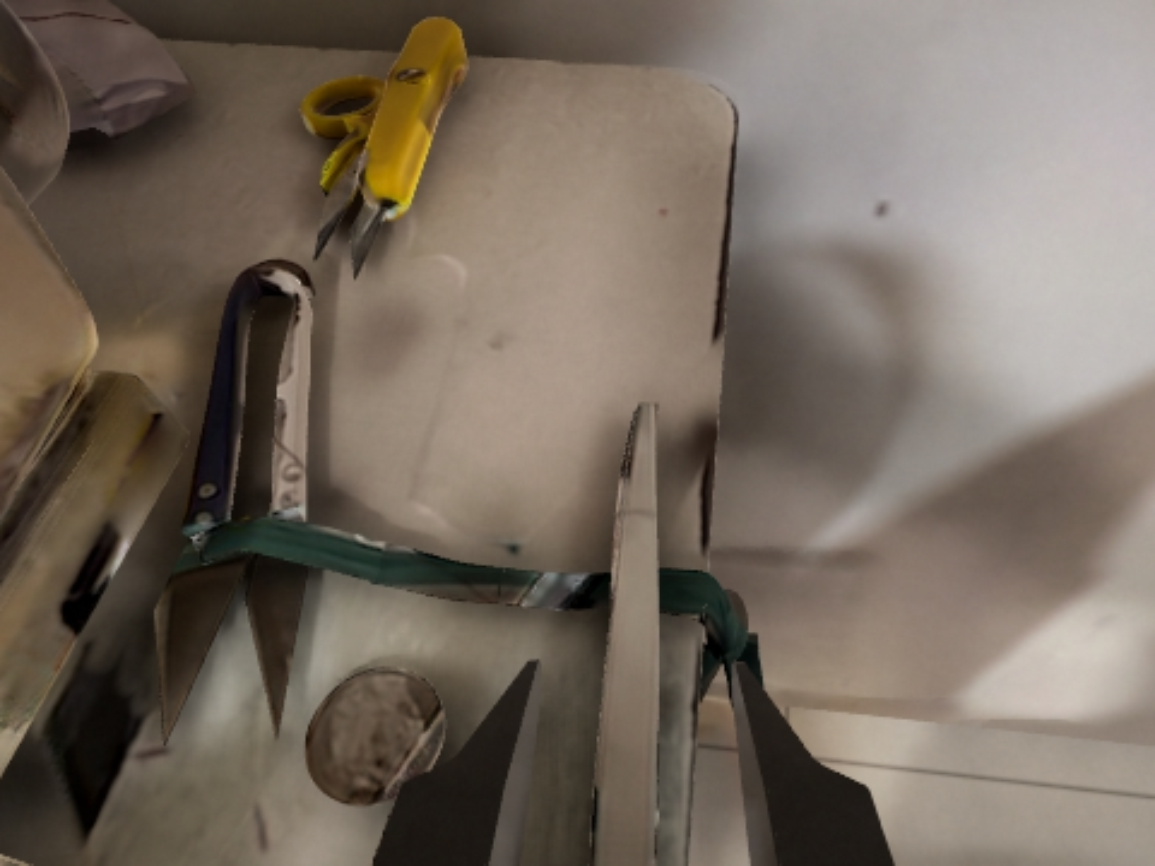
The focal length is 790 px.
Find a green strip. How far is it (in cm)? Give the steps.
Position in the image: (309, 537)
Opposite edges: (195, 534), (610, 595)
Apparent span = √((610 − 195)² + (595 − 534)²) = 419 px
Actual span ≈ 7.5 cm
Depth = focal length × actual span ÷ apparent span = 790 × 7.5 ÷ 419 = 14.1 cm
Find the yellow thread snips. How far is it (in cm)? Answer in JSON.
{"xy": [395, 121], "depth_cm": 22.4}
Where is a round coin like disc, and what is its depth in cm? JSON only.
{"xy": [342, 751], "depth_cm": 12.7}
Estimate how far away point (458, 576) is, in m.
0.147
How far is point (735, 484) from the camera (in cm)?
54.3
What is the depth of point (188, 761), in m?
0.129
